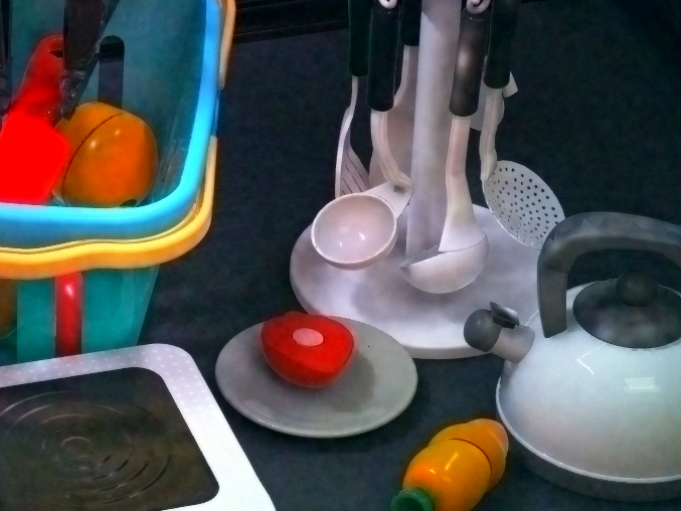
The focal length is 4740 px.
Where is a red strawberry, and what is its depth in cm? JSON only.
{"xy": [306, 352], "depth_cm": 235.7}
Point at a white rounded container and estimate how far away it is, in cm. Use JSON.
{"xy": [628, 445], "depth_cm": 229.2}
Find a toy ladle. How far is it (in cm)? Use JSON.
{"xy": [347, 235], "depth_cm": 241.4}
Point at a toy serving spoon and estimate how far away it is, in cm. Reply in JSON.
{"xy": [430, 273], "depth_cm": 239.1}
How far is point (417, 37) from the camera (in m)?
2.411
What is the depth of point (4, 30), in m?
2.421
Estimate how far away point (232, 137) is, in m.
2.568
